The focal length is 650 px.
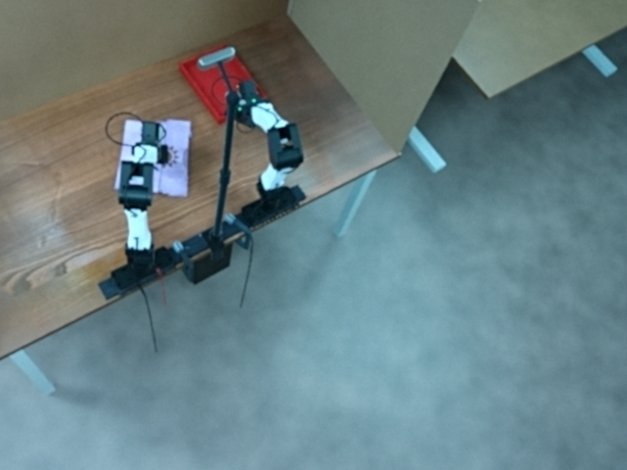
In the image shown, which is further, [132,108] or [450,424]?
[450,424]

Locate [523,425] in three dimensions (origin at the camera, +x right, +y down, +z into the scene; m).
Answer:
(0.940, 0.856, 2.931)

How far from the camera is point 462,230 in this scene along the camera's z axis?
332.5cm

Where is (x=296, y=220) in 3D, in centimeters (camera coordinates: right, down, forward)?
(-8.6, -7.2, 318.3)

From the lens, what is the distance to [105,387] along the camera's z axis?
8.801 feet

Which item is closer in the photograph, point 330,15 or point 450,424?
point 330,15

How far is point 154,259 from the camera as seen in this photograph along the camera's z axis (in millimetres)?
2141

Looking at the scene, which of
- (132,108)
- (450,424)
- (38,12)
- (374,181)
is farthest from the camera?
(374,181)

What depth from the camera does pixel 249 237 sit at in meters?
2.269

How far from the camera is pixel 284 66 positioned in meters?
2.639

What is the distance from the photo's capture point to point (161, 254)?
7.056 ft

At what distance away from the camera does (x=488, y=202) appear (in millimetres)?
3426

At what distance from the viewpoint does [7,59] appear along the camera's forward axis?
2093mm

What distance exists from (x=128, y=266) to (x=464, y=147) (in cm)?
211.3

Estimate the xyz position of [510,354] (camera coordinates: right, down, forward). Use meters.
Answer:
(0.927, 0.561, 3.073)

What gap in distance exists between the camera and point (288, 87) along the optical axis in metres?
2.597

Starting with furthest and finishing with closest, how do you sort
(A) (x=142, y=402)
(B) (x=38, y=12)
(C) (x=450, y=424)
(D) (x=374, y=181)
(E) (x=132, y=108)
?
(D) (x=374, y=181) → (C) (x=450, y=424) → (A) (x=142, y=402) → (E) (x=132, y=108) → (B) (x=38, y=12)

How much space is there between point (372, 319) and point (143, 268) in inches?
51.15

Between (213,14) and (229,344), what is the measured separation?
138.3 cm

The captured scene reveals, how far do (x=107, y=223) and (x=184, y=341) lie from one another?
81.1 centimetres

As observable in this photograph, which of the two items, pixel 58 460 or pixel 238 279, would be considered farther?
pixel 238 279

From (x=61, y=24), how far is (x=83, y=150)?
1.445ft

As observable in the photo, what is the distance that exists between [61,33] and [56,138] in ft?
1.249
